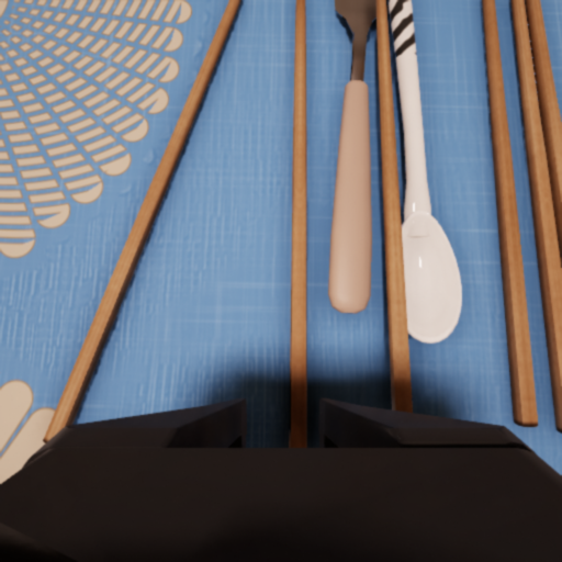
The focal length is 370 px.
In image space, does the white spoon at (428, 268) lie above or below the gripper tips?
above
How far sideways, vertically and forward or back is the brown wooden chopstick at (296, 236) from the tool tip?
1cm right / 6cm up / 3cm forward
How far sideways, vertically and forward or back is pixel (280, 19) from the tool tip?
0cm left / 16cm up / 7cm forward
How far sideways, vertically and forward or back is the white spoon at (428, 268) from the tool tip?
6cm right / 5cm up / 3cm forward
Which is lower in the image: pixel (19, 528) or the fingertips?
pixel (19, 528)
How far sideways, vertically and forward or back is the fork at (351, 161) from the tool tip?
3cm right / 9cm up / 4cm forward
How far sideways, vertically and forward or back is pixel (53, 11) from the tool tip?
11cm left / 17cm up / 7cm forward
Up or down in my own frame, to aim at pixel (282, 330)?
up
